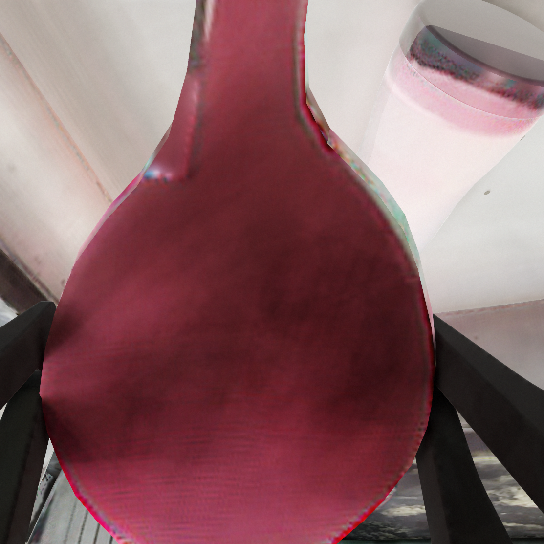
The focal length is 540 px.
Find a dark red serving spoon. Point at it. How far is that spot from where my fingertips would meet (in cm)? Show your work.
Where the fingertips would meet: pixel (234, 326), depth: about 11.9 cm
Dark red serving spoon: pixel (228, 309), depth: about 10.4 cm
Forward = object depth - fingertip depth = 10.4 - 11.9 = -1.5 cm
Right of the fingertips: about -0.1 cm
Down from the fingertips: about -0.4 cm
Distance = sqrt(forward^2 + right^2 + down^2) = sqrt((-1.5)^2 + (-0.1)^2 + (-0.4)^2) = 1.6 cm
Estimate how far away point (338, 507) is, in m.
0.109
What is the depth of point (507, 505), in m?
0.367
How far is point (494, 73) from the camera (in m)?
0.209
